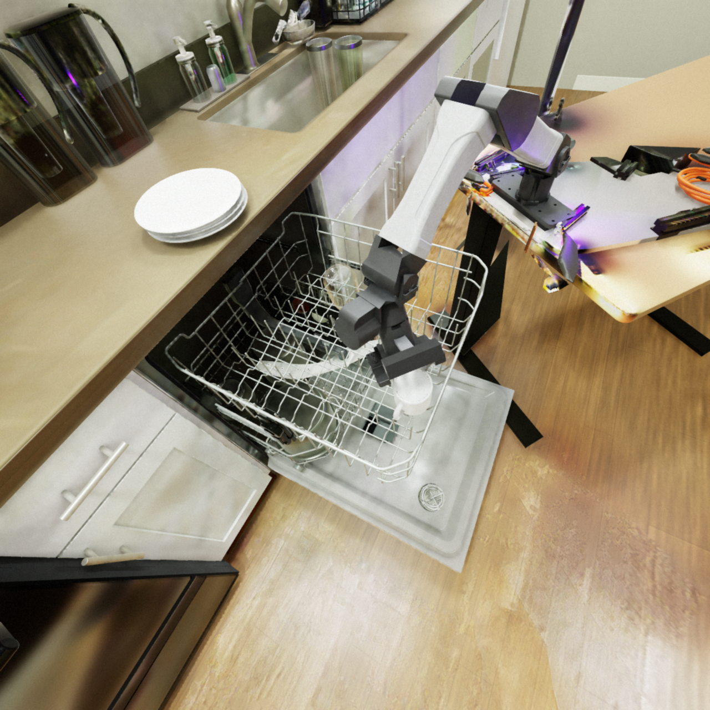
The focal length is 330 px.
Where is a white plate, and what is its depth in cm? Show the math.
Location: (166, 201)
Endpoints: (135, 219), (239, 181)
Apparent size = √((239 - 135)² + (219 - 181)²) = 111 px
Real size ≈ 20.2 cm
Depth = focal length · real size / apparent size = 330 · 20.2 / 111 = 60.1 cm
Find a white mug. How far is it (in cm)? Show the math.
Location: (420, 382)
Endpoints: (393, 394), (432, 393)
Apparent size = √((432 - 393)² + (394 - 393)²) = 39 px
Real size ≈ 7.3 cm
Depth = focal length · real size / apparent size = 330 · 7.3 / 39 = 61.8 cm
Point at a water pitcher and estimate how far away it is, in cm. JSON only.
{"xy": [40, 154], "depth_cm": 69.6}
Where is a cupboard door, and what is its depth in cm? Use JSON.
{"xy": [193, 493], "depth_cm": 82.1}
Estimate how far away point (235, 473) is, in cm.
94.9
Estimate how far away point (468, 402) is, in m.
1.133
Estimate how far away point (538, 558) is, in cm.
104.5
